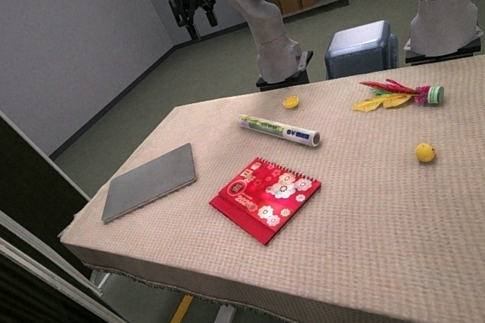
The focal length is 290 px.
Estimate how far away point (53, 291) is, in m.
0.90
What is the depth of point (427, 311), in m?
0.40
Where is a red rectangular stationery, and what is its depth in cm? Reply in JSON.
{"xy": [262, 205], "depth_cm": 64.3}
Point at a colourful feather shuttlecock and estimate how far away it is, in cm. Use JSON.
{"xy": [391, 96], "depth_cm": 74.0}
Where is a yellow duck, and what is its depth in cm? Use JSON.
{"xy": [423, 149], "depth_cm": 55.5}
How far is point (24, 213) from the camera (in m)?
1.43
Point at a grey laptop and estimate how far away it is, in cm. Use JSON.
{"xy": [169, 168], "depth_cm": 91.1}
